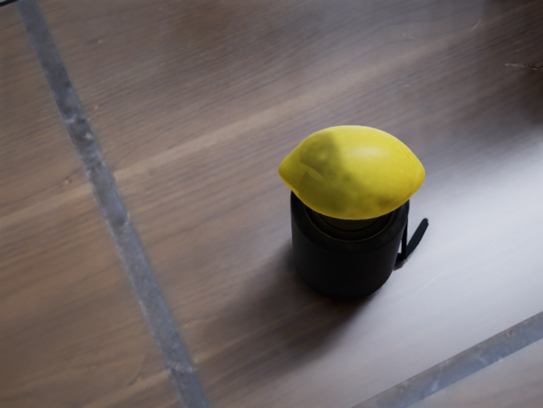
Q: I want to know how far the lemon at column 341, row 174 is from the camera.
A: 47.4cm.
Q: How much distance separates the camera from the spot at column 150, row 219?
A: 63.9cm.
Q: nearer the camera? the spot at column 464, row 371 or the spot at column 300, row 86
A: The spot at column 464, row 371.
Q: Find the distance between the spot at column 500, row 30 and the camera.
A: 70.5cm.
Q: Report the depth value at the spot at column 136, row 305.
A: 60.7cm.
